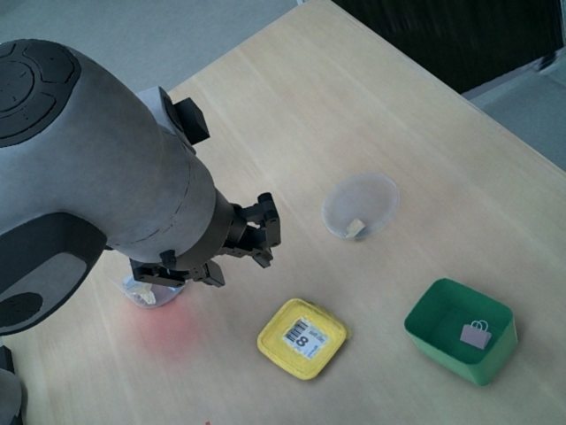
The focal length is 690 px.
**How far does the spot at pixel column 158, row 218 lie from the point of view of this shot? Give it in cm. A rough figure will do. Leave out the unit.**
44

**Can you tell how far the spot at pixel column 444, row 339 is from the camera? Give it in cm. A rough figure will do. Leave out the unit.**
69

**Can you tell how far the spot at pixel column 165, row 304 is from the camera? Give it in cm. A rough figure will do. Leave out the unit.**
88

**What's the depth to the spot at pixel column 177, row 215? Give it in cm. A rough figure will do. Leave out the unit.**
45

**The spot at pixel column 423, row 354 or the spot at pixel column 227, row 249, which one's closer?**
spot at pixel column 227, row 249

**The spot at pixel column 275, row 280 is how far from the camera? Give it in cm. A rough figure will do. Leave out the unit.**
83

